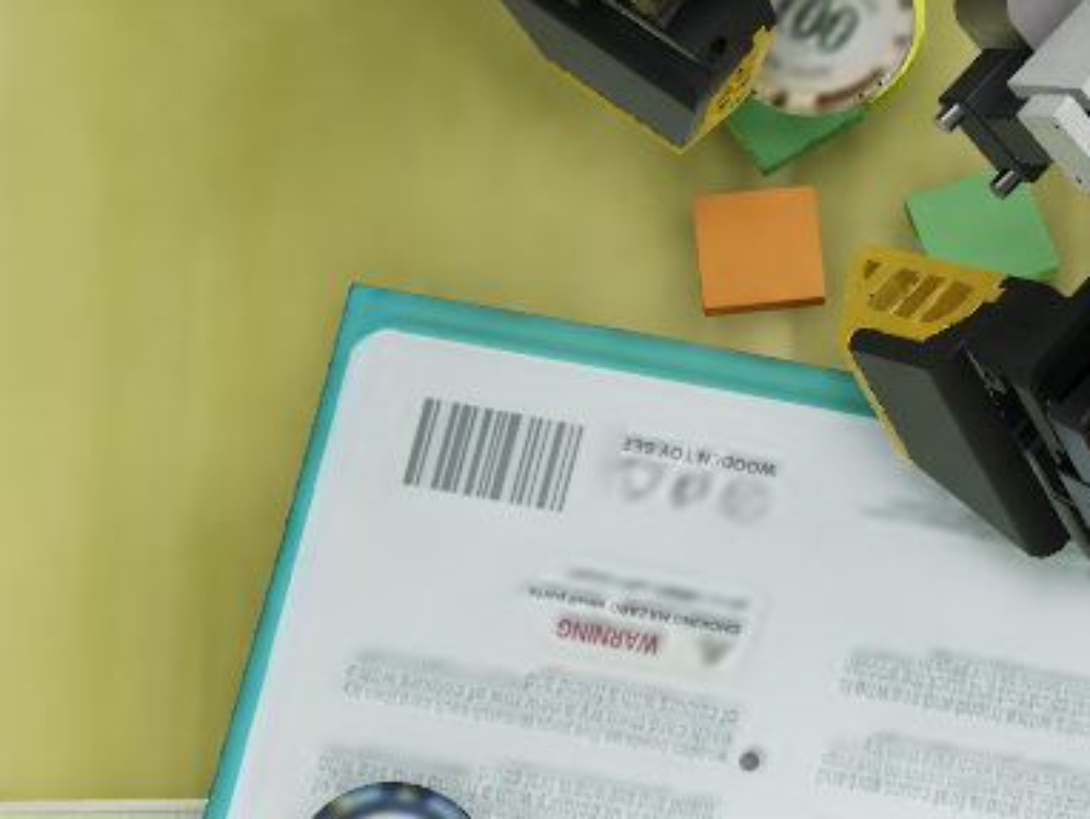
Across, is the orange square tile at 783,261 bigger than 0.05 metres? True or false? False.
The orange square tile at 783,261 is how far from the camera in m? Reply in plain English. That's 1.62 metres.
